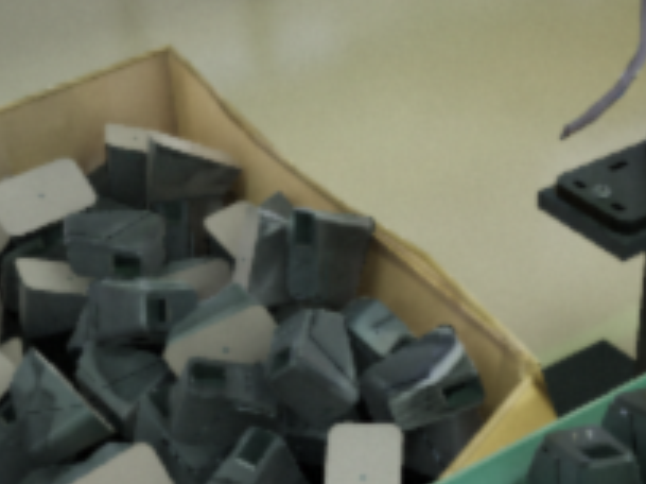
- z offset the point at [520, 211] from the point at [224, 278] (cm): 127.3
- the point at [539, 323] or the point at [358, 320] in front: point at [358, 320]
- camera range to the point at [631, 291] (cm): 197.9
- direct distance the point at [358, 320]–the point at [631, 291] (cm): 126.6
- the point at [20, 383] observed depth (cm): 81.8
